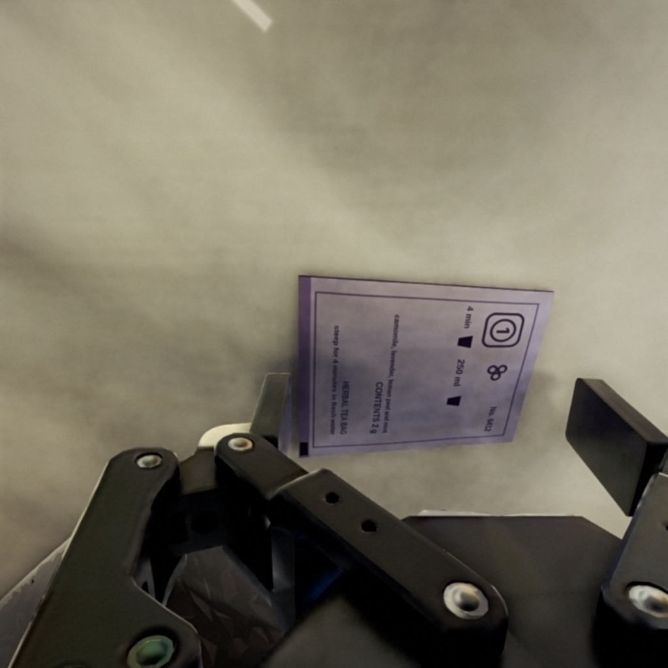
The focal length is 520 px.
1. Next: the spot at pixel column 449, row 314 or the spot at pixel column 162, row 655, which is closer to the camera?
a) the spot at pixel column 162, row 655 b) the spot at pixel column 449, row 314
a
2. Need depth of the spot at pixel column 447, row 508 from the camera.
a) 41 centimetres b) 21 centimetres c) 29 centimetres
b
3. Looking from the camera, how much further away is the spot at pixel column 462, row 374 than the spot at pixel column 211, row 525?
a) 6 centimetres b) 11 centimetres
a
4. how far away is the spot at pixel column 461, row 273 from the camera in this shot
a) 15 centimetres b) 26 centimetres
a
